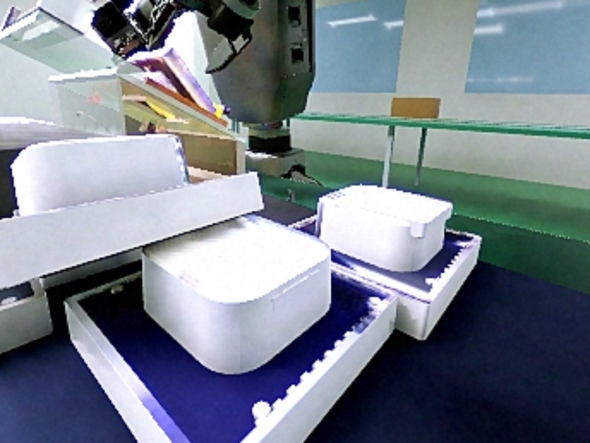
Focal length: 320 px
Prompt: What is the depth value of the clear fixture located at [52, 23]? Tell me briefly.
Response: Estimated at 21.7 cm.

Prompt: Say which is more distant from the camera: the spot at pixel [83, 163] or the spot at pixel [278, 165]. Tell me briefly.
Response: The spot at pixel [278, 165] is the more distant one.

Prompt: From this vantage point, how far off is the spot at pixel [565, 354]? Tell me briefly.
Response: Its depth is about 12.3 cm.

Prompt: I want to know how far the spot at pixel [276, 153] is from the camera. Tell me briefly.
Response: Depth: 59.4 cm.

Prompt: i need the depth for the spot at pixel [160, 24]
Tell me briefly.
Response: 30.5 cm or so.

Prompt: Work out how far the clear fixture located at [52, 23] is from the spot at pixel [290, 385]. Tell me briefly.
Response: Approximately 29.2 cm.

Prompt: dist the spot at pixel [276, 153] to the spot at pixel [83, 163]? Tell me briefly.
Response: approx 50.7 cm

